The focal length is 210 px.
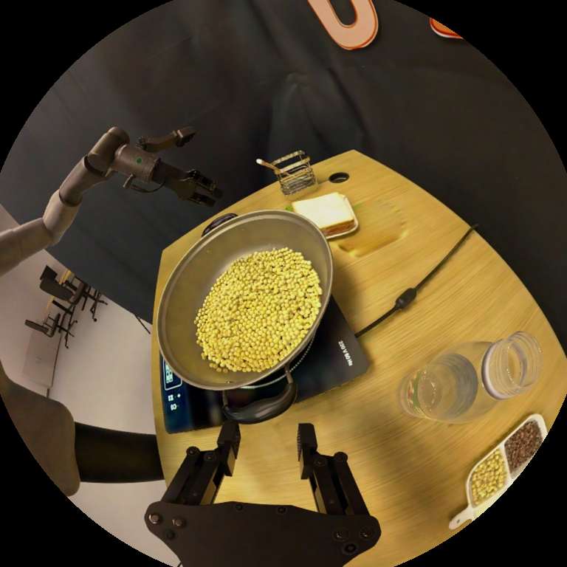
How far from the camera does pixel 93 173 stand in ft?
0.828

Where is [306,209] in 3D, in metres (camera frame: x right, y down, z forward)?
(0.049, -0.162, 0.436)

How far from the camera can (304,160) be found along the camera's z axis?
1.517 feet

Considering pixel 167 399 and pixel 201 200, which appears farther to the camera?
pixel 201 200

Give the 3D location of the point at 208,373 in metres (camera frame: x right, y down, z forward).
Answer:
(-0.103, 0.123, 0.257)

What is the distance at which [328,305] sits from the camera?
0.949 feet

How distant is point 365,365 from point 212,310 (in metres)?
0.262

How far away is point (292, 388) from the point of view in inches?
6.87

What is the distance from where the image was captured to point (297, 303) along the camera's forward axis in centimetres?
30.1

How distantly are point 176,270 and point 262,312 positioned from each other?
17.6 cm

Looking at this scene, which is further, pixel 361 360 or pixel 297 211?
pixel 297 211

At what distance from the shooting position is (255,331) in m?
0.302

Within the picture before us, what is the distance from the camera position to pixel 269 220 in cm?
33.3

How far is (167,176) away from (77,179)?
213 mm

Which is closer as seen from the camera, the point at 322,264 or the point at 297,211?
the point at 322,264

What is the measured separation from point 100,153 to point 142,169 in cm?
9.2

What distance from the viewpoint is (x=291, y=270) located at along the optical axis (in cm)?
33.1
